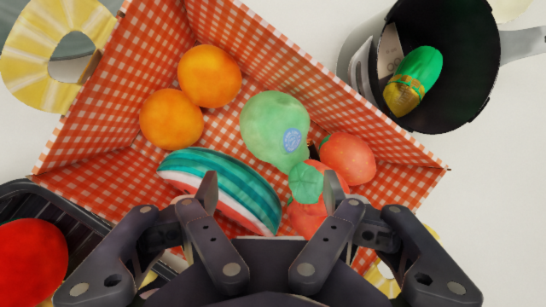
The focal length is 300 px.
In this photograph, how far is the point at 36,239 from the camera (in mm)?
252

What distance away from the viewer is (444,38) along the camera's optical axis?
28.6 cm

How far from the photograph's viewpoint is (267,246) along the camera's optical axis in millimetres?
121

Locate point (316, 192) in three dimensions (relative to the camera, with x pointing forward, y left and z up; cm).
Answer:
(23.9, -3.5, -3.1)

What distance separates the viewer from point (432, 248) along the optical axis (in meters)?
0.116

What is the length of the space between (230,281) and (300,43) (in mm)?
262

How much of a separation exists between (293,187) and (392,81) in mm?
135

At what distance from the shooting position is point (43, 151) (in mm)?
200

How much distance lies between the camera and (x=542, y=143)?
363 mm

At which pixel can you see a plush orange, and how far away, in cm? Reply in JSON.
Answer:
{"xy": [158, 112], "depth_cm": 25.1}

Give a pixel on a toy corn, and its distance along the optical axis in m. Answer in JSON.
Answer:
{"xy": [422, 59], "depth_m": 0.271}

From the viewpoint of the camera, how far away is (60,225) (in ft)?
1.005

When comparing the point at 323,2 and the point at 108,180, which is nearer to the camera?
the point at 108,180

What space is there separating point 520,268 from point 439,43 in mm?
329

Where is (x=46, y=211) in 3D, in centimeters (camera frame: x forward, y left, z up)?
(30.2, 23.2, -6.0)

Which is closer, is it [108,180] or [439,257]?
[439,257]

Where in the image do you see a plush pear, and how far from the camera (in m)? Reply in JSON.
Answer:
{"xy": [260, 123], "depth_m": 0.239}

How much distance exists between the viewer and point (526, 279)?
1.321ft

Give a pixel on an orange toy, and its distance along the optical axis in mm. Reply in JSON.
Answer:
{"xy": [211, 71], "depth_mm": 246}

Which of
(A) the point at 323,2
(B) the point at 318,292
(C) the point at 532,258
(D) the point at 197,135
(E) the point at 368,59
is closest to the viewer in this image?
(B) the point at 318,292

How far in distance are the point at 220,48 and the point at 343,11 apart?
13.4cm
